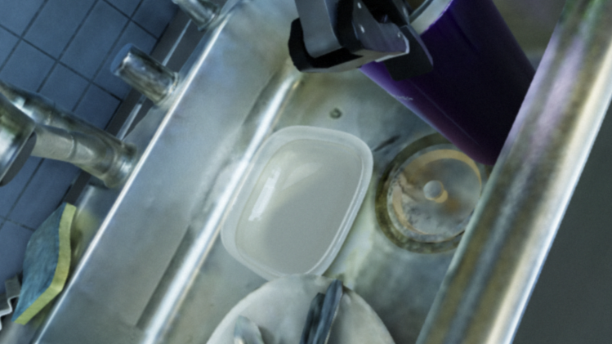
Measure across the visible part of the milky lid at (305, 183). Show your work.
Physical span ≈ 15.1 cm
Edges: (259, 275), (332, 130)
Apparent span = √((332 - 259)² + (275 - 130)²) = 162 px
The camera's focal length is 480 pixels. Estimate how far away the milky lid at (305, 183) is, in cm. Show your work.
Distance from the camera = focal length × physical span / apparent span = 480 × 15.1 / 162 = 44.7 cm
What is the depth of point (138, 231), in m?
0.52
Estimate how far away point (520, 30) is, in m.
0.36
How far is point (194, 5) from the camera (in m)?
0.55
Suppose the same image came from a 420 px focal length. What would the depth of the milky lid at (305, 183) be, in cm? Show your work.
Distance from the camera = focal length × physical span / apparent span = 420 × 15.1 / 162 = 39.1 cm
